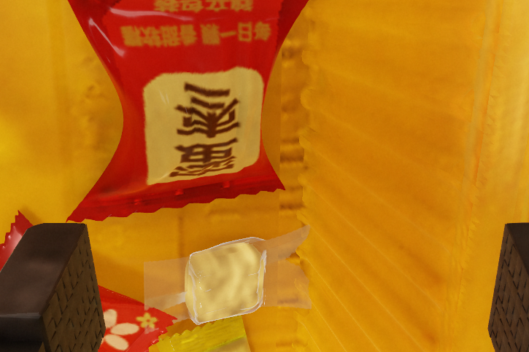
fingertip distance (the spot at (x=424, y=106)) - 0.058 meters.
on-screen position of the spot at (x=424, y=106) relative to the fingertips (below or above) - Above.
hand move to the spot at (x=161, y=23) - Left 0.028 meters, up 0.014 meters, forward 0.064 meters.
